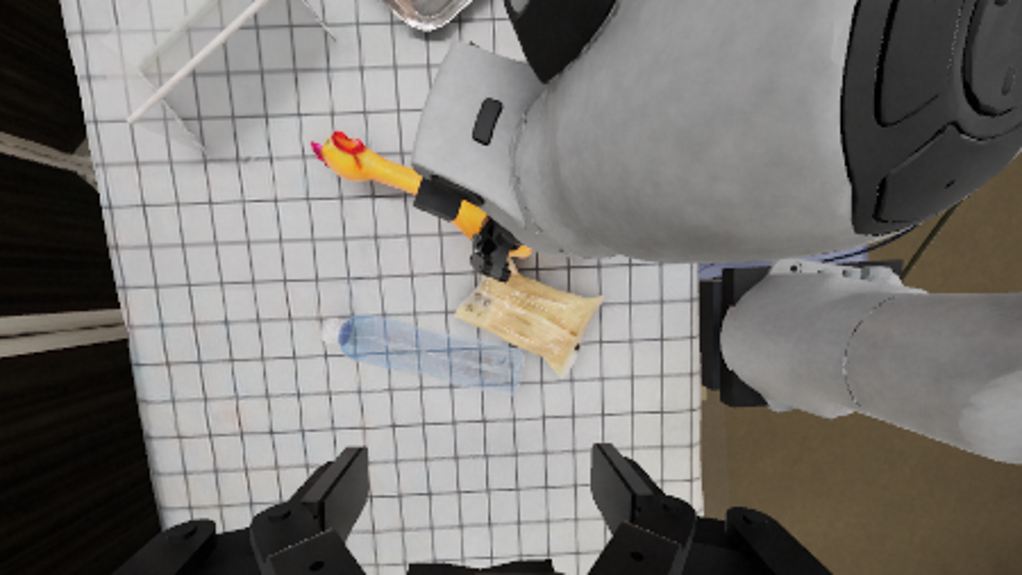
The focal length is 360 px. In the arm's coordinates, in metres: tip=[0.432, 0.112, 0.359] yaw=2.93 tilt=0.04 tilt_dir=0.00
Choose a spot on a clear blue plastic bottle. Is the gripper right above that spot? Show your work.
Clear blue plastic bottle: pixel (487, 357)
Where the gripper would land: (491, 345)
Error right in the image ≈ -0.004 m
Error up in the image ≈ -0.011 m
Image right, in the arm's axes = (cos(yaw), sin(yaw)) = (cos(2.93), sin(2.93)) = (-0.978, 0.210)
Image up, in the arm's axes = (-sin(yaw), cos(yaw)) = (-0.210, -0.978)
Move = error right * image right + error up * image up = -0.004 * (-0.978, 0.210) + (-0.011) * (-0.210, -0.978) = (0.006, 0.010) m
Goal = tip + move = (0.432, 0.112) + (0.006, 0.010) = (0.438, 0.122) m
Length of the move = sqrt(0.006^2 + 0.010^2) = 0.012 m
Lined up (within 0.02 m)? 0.012 < 0.02, so yes
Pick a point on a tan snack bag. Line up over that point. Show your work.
Tan snack bag: pixel (550, 317)
Where the gripper would land: (491, 345)
Error right in the image ≈ 0.069 m
Error up in the image ≈ 0.033 m
Image right, in the arm's axes = (cos(yaw), sin(yaw)) = (cos(2.93), sin(2.93)) = (-0.978, 0.210)
Image up, in the arm's axes = (-sin(yaw), cos(yaw)) = (-0.210, -0.978)
Move = error right * image right + error up * image up = 0.069 * (-0.978, 0.210) + 0.033 * (-0.210, -0.978) = (-0.074, -0.018) m
Goal = tip + move = (0.432, 0.112) + (-0.074, -0.018) = (0.358, 0.094) m
Length of the move = sqrt((-0.074)^2 + (-0.018)^2) = 0.076 m
Lined up to begin with (within 0.02 m)? 0.076 >= 0.02, so no
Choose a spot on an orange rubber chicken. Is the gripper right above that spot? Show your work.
Orange rubber chicken: pixel (371, 164)
Where the gripper would land: (491, 345)
Error right in the image ≈ -0.126 m
Error up in the image ≈ 0.191 m
Image right, in the arm's axes = (cos(yaw), sin(yaw)) = (cos(2.93), sin(2.93)) = (-0.978, 0.210)
Image up, in the arm's axes = (-sin(yaw), cos(yaw)) = (-0.210, -0.978)
Move = error right * image right + error up * image up = -0.126 * (-0.978, 0.210) + 0.191 * (-0.210, -0.978) = (0.083, -0.213) m
Goal = tip + move = (0.432, 0.112) + (0.083, -0.213) = (0.515, -0.101) m
Length of the move = sqrt(0.083^2 + (-0.213)^2) = 0.229 m
Lined up (within 0.02 m)? 0.229 >= 0.02, so no
